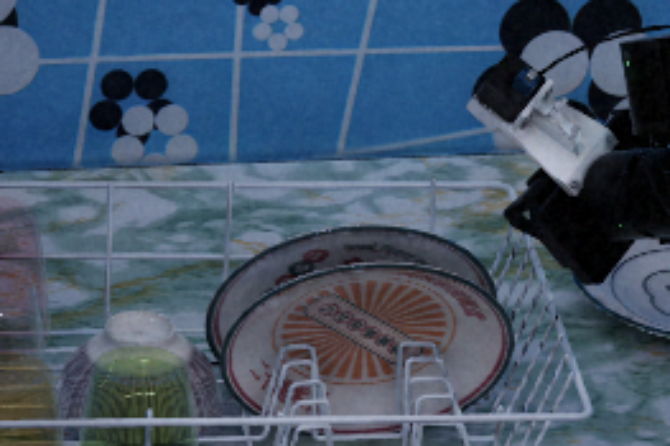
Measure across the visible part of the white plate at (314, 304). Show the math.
Real span ≈ 19.4 cm
Edges: (224, 338), (514, 338)
Apparent span = 514 − 224 = 290 px
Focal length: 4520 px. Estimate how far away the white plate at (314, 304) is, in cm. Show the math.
Distance from the camera = focal length × real span / apparent span = 4520 × 19.4 / 290 = 302.4 cm
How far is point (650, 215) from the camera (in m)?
2.82
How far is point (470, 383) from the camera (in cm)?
306.1
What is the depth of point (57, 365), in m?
3.14
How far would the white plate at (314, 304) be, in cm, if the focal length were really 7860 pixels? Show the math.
Distance from the camera = focal length × real span / apparent span = 7860 × 19.4 / 290 = 525.8 cm
